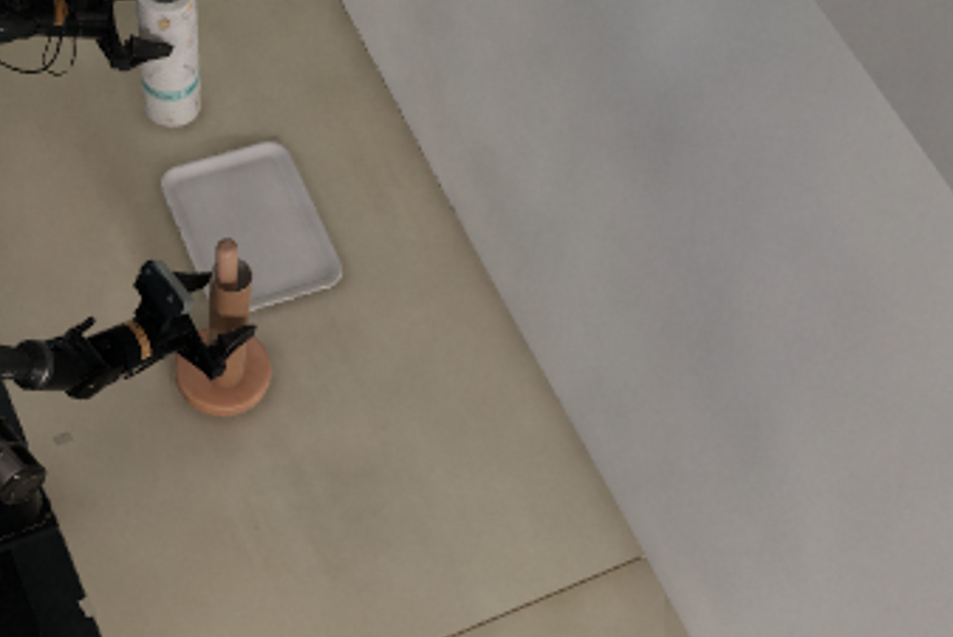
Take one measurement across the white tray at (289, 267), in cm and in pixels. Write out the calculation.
Actual size: about 19.7 cm
Opposite edges: (189, 253), (313, 201)
Apparent size = sqrt((313 - 189)^2 + (253 - 201)^2) = 134 px
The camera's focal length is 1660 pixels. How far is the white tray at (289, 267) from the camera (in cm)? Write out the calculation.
Depth = focal length * actual size / apparent size = 1660 * 19.7 / 134 = 244.0 cm
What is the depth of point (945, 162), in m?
1.340
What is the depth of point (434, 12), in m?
2.235
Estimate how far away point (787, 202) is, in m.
1.575
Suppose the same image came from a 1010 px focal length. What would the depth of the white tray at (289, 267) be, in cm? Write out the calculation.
Depth = focal length * actual size / apparent size = 1010 * 19.7 / 134 = 148.5 cm
